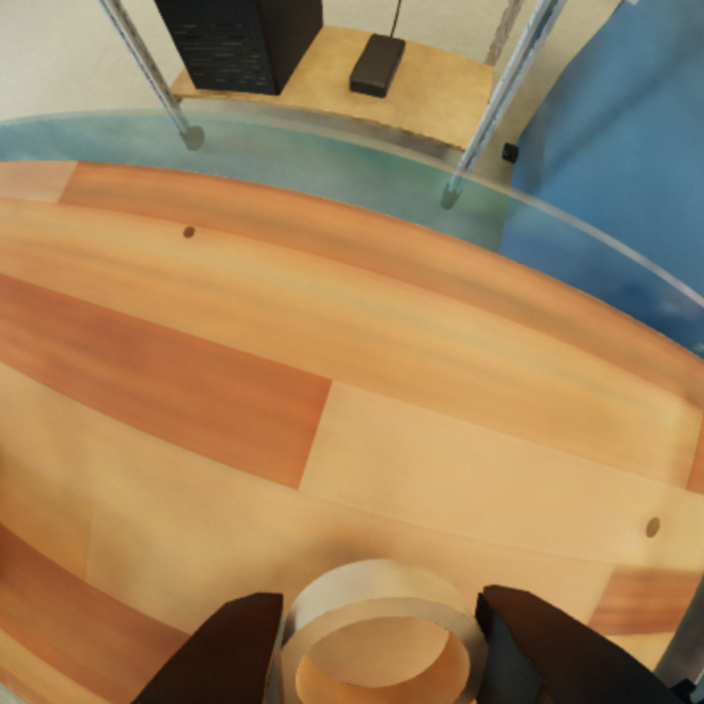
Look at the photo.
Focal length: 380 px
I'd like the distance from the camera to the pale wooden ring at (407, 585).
Roughly 57mm from the viewpoint.
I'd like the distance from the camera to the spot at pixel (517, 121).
Roughly 710mm from the viewpoint.
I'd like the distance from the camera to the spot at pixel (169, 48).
Roughly 725mm from the viewpoint.
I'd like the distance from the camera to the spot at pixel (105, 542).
Roughly 90mm from the viewpoint.
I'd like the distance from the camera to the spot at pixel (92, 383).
Roughly 96mm from the viewpoint.
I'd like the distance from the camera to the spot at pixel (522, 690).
Roughly 36mm from the viewpoint.
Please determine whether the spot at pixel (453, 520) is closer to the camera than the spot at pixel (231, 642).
no
